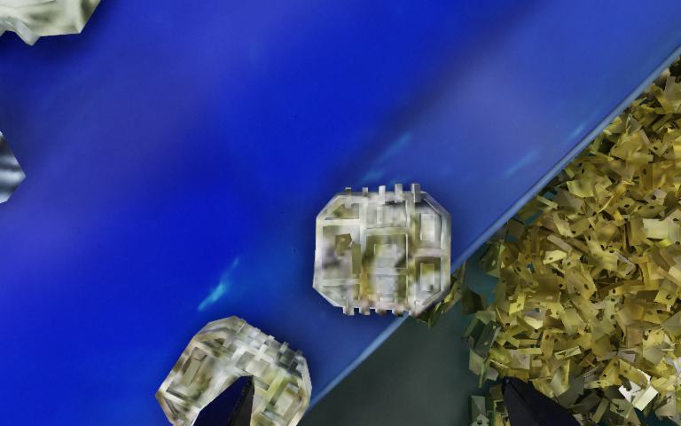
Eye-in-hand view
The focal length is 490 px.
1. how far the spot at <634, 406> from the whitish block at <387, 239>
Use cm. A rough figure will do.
12
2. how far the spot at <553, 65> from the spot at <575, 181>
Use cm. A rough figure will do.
5
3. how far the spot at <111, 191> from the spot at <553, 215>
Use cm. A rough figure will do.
17
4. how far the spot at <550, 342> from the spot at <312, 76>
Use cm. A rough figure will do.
14
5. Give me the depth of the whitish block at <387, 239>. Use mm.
170
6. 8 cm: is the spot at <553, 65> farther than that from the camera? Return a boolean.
true
